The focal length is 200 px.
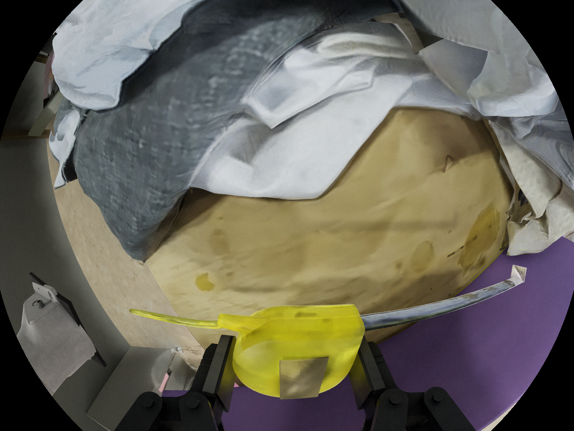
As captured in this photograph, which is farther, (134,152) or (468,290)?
(468,290)

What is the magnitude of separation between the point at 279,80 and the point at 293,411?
0.908ft

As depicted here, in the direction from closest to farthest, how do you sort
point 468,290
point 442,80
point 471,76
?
1. point 471,76
2. point 442,80
3. point 468,290

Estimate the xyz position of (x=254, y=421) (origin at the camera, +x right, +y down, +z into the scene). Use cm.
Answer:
(-3.5, 22.4, 13.9)

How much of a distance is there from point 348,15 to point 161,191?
0.139 meters

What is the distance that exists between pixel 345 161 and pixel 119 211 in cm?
15.2

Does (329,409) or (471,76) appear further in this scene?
(329,409)

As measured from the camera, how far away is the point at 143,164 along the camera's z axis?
0.089 metres

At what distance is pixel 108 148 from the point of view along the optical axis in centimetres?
8.7

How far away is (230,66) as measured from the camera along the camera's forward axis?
0.207ft

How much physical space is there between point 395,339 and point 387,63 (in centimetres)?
24.1

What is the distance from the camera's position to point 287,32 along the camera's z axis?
0.185 feet

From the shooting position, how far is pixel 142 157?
8.6 centimetres

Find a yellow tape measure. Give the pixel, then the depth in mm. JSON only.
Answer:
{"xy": [308, 339], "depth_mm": 70}

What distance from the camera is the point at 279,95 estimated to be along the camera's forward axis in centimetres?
9.6

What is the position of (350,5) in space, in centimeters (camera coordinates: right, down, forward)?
(3.2, -10.6, 6.0)

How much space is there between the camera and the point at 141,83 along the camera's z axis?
0.070 metres

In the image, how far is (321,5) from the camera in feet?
0.161
